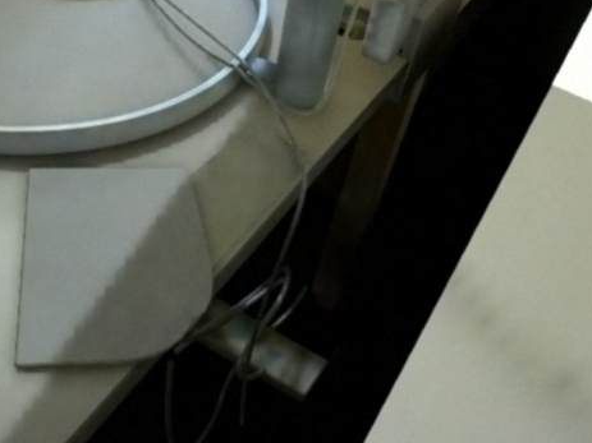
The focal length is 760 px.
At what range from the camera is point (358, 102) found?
66.3 centimetres

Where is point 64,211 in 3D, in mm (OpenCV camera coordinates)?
(-154, -7, 512)

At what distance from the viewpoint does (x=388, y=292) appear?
1.424 m

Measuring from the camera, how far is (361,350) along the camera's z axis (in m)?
1.322

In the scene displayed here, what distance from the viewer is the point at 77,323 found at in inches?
17.86

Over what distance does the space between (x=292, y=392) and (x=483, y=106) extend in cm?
112.2

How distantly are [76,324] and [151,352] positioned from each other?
0.049 metres

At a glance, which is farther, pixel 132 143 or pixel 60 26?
pixel 60 26

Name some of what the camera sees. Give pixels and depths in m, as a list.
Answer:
- flat white sheet (113, 259): 0.490 m
- white power strip (405, 4): 0.663 m

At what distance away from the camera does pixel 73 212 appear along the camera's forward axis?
0.512 meters

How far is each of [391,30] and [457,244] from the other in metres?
1.093

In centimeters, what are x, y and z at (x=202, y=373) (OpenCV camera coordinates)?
(-16.6, 27.1, 137.0)

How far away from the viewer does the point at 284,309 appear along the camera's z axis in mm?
1499

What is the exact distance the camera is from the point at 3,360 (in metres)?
0.435

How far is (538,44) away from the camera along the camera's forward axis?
2192mm

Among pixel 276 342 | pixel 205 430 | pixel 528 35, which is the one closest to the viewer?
pixel 205 430

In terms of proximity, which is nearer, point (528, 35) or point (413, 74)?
point (413, 74)

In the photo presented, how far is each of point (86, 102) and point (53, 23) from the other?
0.114 metres
